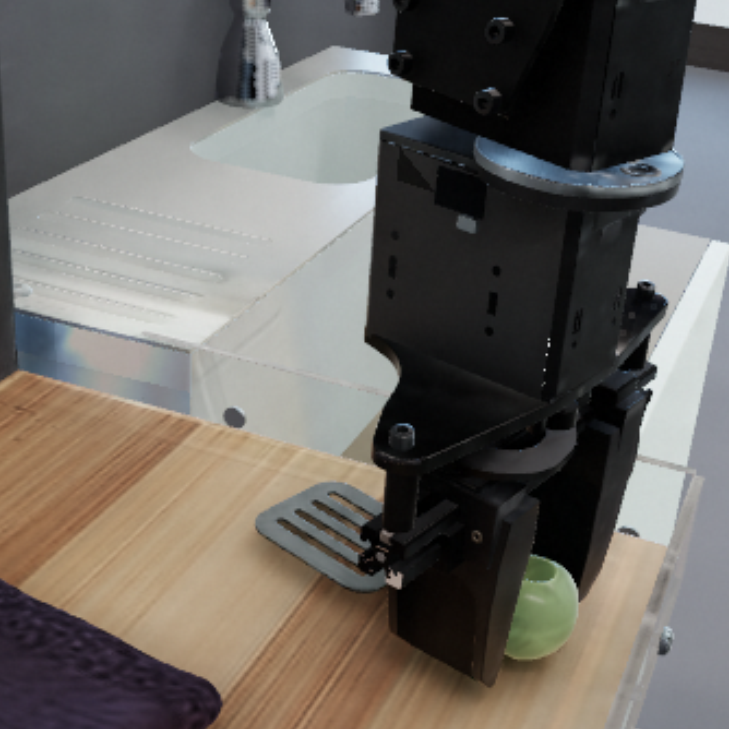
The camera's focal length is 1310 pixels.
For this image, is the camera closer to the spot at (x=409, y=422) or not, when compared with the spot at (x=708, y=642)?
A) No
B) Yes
B
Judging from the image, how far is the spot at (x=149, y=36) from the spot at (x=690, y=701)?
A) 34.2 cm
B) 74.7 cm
B
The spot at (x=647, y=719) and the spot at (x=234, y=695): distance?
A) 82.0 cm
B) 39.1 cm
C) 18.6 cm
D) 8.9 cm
A
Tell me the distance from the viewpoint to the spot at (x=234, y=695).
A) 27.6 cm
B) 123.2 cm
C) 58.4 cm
A
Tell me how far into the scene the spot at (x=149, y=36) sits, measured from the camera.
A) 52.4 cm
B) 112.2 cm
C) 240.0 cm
A
